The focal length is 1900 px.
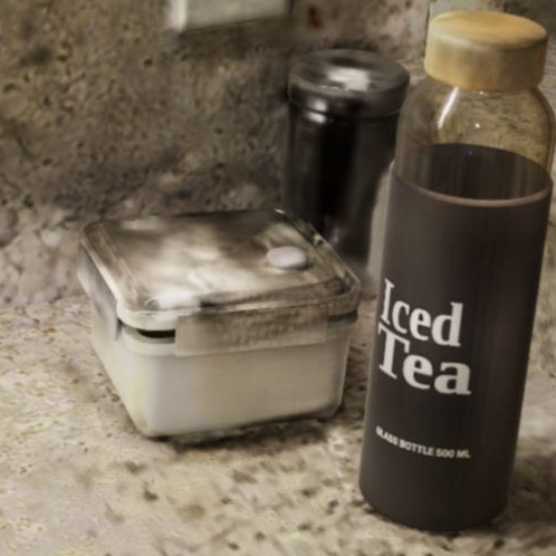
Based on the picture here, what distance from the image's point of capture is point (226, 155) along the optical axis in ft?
3.519

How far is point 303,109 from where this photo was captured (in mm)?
1039

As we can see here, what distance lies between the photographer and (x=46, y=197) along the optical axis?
3.360ft

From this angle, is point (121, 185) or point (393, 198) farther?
point (121, 185)

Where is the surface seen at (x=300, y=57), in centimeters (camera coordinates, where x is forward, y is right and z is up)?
(105.6, 1.3, 12.3)

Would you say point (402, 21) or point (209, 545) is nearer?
point (209, 545)

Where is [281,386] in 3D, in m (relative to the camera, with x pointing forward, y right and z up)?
(0.924, 0.002, -0.053)

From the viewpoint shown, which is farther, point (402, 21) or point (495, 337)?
point (402, 21)

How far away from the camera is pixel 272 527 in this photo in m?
0.854

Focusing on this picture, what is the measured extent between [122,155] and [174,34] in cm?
7.3

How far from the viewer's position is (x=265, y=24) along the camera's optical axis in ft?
3.447

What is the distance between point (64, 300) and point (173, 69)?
14.2 centimetres

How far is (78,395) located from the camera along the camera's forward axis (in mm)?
954

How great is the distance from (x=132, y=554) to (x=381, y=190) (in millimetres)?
307

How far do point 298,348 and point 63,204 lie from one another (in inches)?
7.35

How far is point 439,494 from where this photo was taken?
847 mm

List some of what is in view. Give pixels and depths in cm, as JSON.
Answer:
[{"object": "food container", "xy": [229, 323], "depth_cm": 89.4}, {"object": "glass bottle", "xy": [456, 218], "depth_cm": 79.4}]

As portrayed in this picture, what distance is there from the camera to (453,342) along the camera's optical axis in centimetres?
81.6
